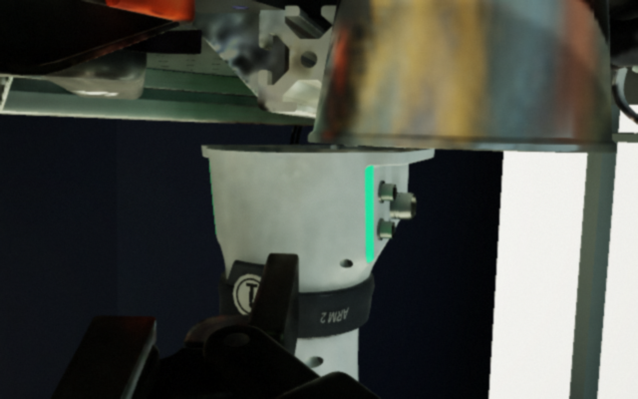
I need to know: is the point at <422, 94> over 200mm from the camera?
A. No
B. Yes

A. No

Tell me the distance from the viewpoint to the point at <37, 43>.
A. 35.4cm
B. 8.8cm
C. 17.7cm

C. 17.7cm

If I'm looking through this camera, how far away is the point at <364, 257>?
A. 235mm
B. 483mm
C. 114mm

B. 483mm

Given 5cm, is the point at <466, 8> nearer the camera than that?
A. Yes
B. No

B. No

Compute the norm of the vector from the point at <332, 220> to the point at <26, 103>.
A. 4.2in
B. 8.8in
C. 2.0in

B. 8.8in

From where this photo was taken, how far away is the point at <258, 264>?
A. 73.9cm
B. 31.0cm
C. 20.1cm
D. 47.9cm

D. 47.9cm

